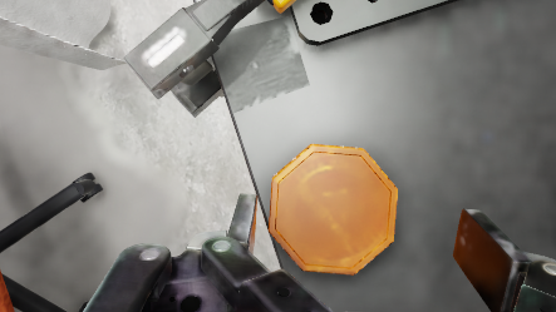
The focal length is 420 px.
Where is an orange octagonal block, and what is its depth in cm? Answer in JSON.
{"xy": [314, 221], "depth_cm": 21.0}
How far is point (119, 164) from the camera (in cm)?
102.7
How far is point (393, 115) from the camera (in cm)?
21.4
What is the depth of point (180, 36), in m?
0.166
